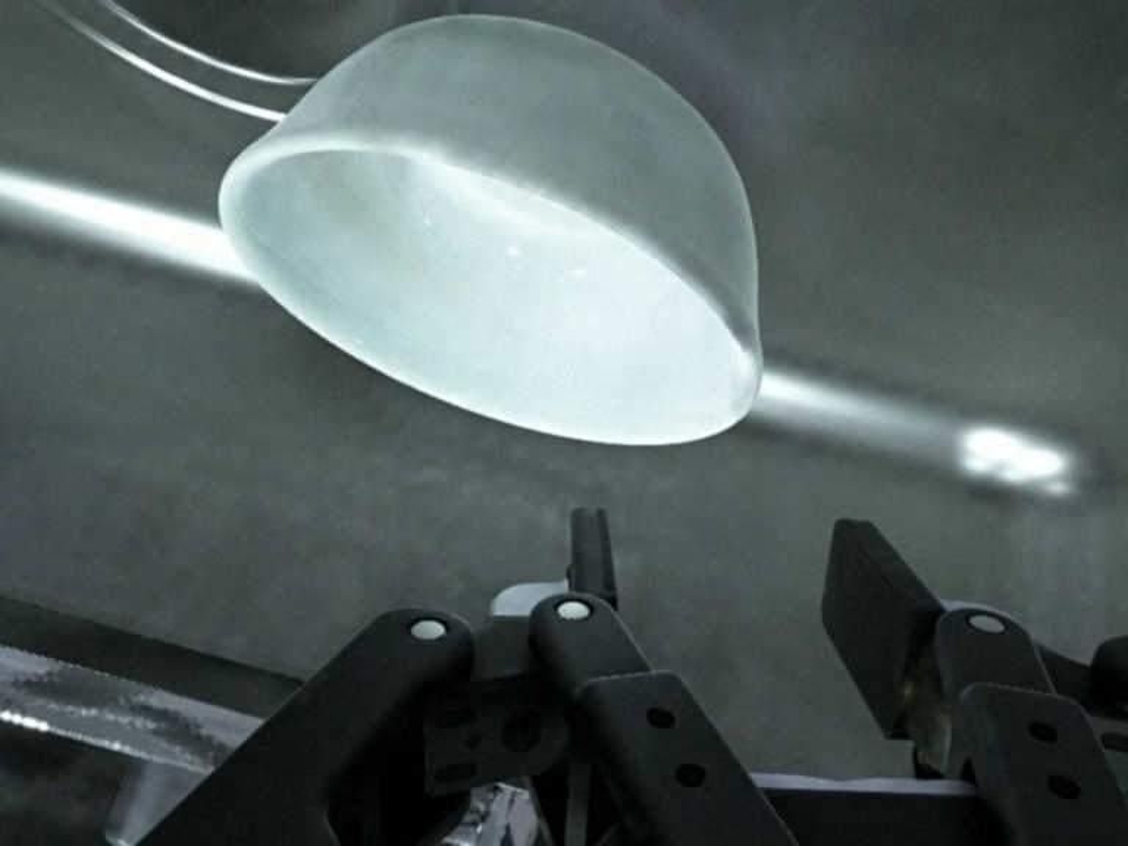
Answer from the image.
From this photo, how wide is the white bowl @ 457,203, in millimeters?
91

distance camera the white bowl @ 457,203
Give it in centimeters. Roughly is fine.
24

